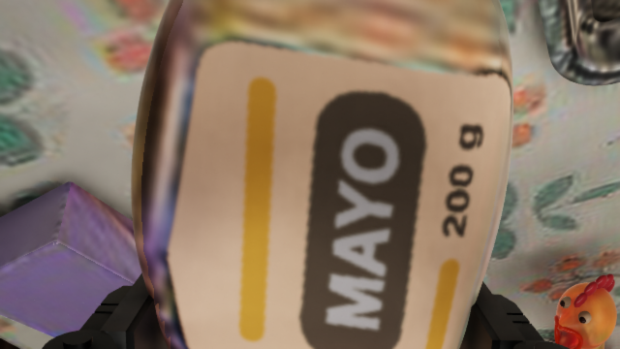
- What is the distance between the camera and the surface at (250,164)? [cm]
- 11.3 centimetres
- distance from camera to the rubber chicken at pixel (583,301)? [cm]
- 36.6 centimetres
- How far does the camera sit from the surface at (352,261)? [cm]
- 11.7 centimetres
